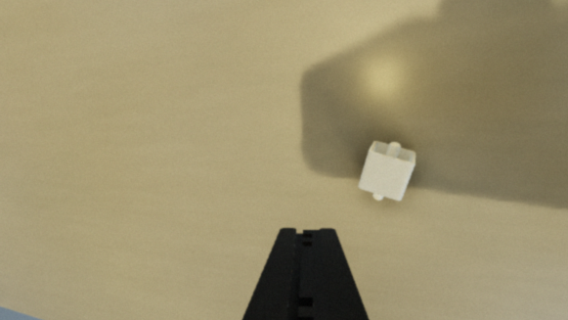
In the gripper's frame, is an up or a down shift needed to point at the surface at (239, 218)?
down
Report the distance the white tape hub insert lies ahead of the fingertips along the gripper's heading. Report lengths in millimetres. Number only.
49
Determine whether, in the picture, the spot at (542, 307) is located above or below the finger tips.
below
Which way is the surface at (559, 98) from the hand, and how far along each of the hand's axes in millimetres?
89 to the right, 38 up and 44 forward
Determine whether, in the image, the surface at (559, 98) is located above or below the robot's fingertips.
above
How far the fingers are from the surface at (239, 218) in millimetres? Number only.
112
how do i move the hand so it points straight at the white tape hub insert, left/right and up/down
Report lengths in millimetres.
30 to the right and 9 up
